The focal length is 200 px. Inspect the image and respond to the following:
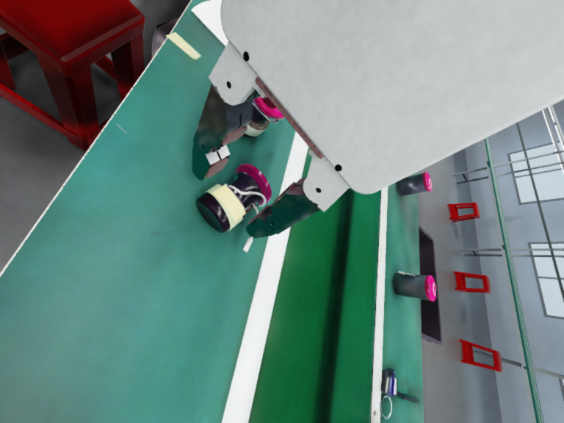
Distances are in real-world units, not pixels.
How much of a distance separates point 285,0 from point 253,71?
4.1 centimetres

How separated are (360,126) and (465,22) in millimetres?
53

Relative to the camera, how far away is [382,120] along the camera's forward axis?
11.1cm

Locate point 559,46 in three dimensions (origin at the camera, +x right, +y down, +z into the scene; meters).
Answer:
(0.096, -0.057, 0.069)

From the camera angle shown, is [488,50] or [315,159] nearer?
[488,50]

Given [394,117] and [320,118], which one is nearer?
[394,117]

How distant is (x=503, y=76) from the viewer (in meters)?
0.08

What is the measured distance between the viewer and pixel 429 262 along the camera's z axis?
4.675 feet

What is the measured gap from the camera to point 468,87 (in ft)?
0.28

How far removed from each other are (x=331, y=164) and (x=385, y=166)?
0.115ft

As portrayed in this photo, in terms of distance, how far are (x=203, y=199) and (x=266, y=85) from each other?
18.0 centimetres

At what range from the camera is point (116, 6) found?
53.7 centimetres

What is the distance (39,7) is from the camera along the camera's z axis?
1.449ft

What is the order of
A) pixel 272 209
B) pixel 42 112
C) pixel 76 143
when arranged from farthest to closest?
pixel 76 143 → pixel 42 112 → pixel 272 209

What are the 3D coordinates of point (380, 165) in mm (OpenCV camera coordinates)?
(61, -29, 125)

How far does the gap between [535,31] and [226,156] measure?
238mm

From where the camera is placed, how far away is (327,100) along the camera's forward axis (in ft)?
0.39

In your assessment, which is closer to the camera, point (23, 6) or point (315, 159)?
point (315, 159)

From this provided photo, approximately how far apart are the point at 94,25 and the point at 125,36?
7.2cm

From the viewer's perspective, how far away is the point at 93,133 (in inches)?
28.99

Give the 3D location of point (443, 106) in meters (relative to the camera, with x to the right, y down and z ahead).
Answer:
(0.076, -0.049, 0.094)

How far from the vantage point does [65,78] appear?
49.9cm

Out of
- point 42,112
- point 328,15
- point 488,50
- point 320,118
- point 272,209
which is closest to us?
point 488,50
